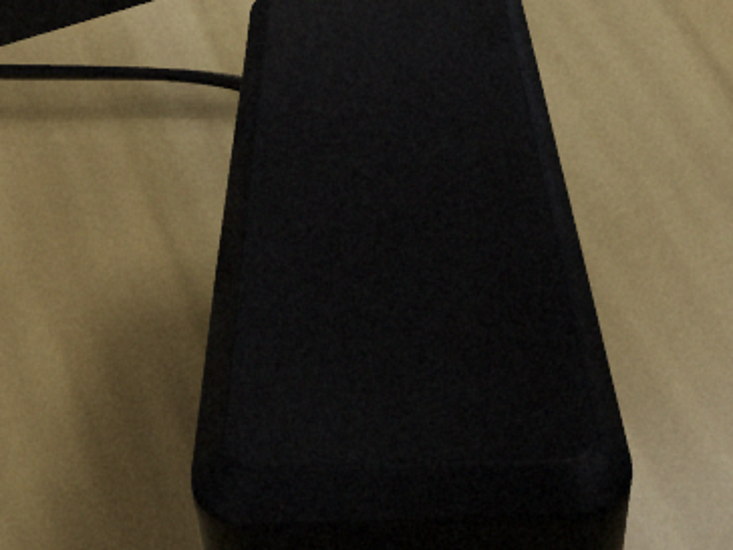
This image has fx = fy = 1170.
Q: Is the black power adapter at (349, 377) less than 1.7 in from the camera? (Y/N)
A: N
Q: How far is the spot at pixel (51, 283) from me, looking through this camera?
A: 7 in
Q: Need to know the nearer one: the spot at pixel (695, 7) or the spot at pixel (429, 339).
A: the spot at pixel (429, 339)
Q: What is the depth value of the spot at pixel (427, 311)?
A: 3 in
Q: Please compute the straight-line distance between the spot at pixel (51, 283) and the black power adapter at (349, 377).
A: 4 in
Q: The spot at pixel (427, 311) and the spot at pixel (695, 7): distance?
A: 5 in
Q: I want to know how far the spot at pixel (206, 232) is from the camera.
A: 7 in
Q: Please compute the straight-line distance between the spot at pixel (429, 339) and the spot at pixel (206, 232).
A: 4 in
